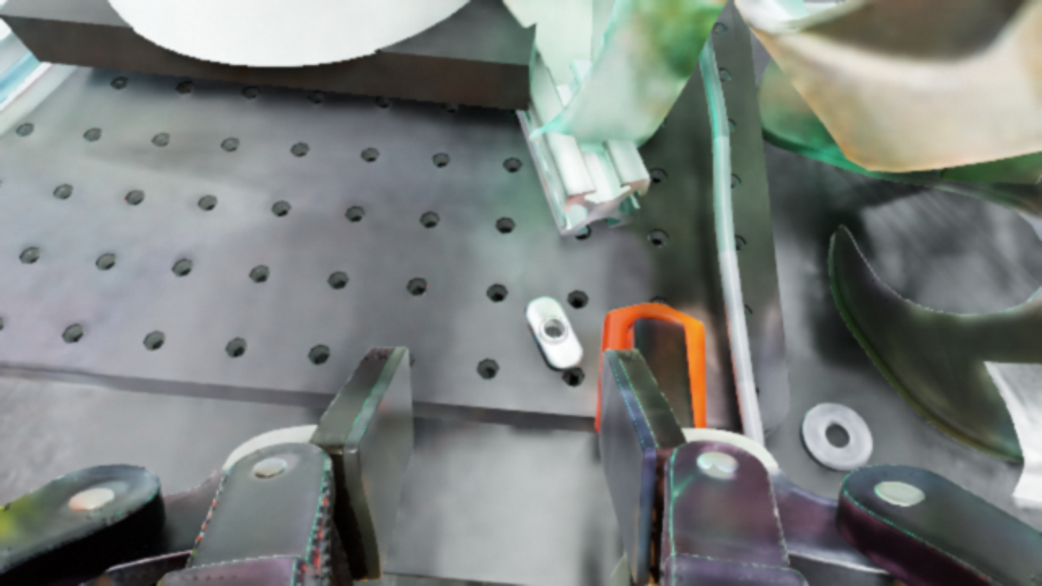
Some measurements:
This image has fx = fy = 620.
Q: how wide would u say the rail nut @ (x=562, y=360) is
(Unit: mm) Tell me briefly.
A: The rail nut @ (x=562, y=360) measures 12 mm across.
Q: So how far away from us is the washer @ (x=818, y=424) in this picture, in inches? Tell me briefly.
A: Relative to the camera, the washer @ (x=818, y=424) sits at a depth of 7 in.
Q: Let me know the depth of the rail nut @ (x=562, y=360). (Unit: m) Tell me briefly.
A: The distance between the lens and the rail nut @ (x=562, y=360) is 0.18 m.
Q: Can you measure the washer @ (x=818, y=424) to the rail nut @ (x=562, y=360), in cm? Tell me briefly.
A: A straight line from the washer @ (x=818, y=424) to the rail nut @ (x=562, y=360) would be 8 cm long.
